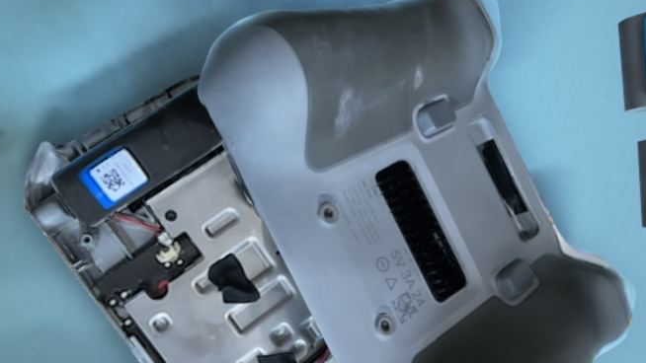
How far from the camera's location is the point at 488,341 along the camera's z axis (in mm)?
187

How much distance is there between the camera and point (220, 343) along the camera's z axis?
194 millimetres

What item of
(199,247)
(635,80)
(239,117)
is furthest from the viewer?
(199,247)

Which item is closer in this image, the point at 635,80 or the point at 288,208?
the point at 635,80

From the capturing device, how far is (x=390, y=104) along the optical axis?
192 millimetres

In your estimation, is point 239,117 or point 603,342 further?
point 603,342

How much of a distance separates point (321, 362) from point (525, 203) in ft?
0.33

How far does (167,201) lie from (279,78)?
0.06 meters

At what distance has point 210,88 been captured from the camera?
0.17 meters

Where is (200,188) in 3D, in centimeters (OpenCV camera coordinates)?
(-4.3, 0.3, 19.8)

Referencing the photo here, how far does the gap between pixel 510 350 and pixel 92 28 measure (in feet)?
0.62

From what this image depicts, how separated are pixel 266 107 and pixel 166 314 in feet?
0.26

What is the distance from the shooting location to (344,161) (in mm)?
186

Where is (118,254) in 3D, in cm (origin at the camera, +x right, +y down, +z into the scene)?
(-7.1, 2.6, 19.6)

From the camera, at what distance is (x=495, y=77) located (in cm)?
25.2

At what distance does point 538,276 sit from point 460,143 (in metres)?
0.06

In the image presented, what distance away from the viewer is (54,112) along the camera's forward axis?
0.21m

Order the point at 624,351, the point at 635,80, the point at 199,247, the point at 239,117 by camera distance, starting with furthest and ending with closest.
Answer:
1. the point at 624,351
2. the point at 199,247
3. the point at 239,117
4. the point at 635,80

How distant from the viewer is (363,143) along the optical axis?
189 mm

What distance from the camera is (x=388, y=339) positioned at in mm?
178

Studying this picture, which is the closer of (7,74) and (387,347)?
(387,347)

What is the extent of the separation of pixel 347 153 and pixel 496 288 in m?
0.07

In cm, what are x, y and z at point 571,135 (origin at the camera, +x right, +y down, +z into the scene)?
(11.4, -2.1, 25.8)
